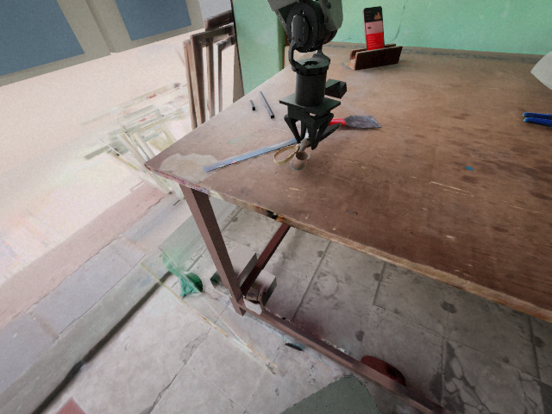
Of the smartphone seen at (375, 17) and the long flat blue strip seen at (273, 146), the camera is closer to the long flat blue strip.
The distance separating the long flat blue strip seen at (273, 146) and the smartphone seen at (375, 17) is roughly 75cm.
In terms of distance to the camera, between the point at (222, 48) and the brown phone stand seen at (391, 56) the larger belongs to the point at (222, 48).
